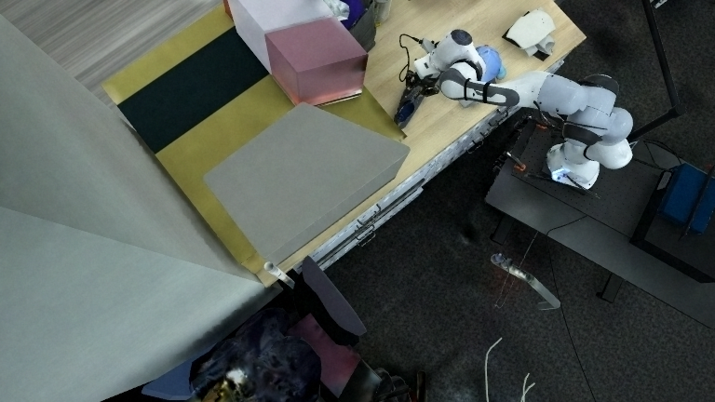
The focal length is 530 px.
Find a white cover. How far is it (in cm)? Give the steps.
Pixel: (530, 27)
Opposite edges: (520, 17), (551, 48)
Span in the image = √((551 - 520)² + (48 - 17)²) = 44 px
Physical span ≈ 18.4 cm
Depth = focal length × physical span / span in the image = 530 × 18.4 / 44 = 221.6 cm
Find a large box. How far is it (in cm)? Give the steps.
Pixel: (322, 174)
Opposite edges: (236, 224), (365, 127)
Span in the image = √((365 - 236)² + (224 - 127)²) = 161 px
Physical span ≈ 43.7 cm
Depth = focal length × physical span / span in the image = 530 × 43.7 / 161 = 143.9 cm
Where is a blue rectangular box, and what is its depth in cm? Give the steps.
Pixel: (679, 212)
Opposite edges: (668, 220), (692, 166)
Span in the image = √((692 - 668)² + (220 - 166)²) = 59 px
Physical span ≈ 23.6 cm
Depth = focal length × physical span / span in the image = 530 × 23.6 / 59 = 212.0 cm
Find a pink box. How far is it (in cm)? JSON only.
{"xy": [316, 56], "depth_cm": 151.2}
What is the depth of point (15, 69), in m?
0.889
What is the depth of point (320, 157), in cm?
145.3
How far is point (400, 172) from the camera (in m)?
2.098
